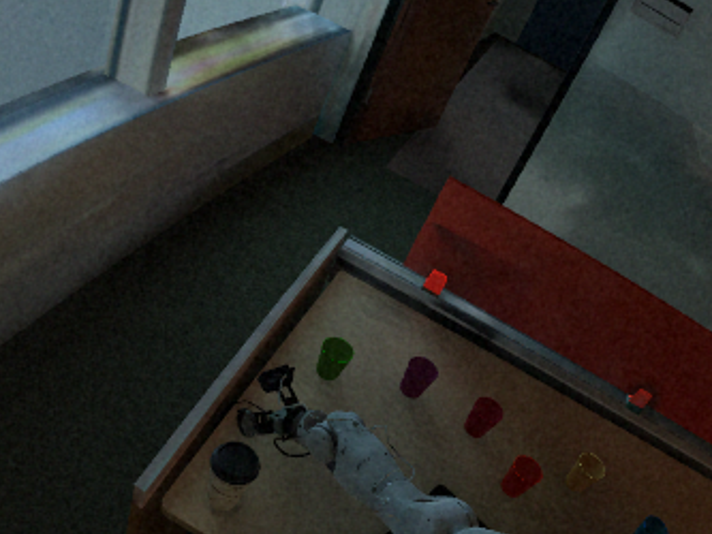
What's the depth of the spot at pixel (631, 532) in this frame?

~1.63 meters

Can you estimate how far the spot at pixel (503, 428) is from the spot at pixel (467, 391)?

~0.14 meters

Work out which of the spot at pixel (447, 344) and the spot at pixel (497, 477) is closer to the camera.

the spot at pixel (497, 477)

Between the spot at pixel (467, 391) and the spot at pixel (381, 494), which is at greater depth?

the spot at pixel (467, 391)

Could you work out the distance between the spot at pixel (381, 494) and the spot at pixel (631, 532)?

~0.89 meters

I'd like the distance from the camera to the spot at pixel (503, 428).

~1.76 meters

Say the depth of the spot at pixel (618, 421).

~1.95 meters

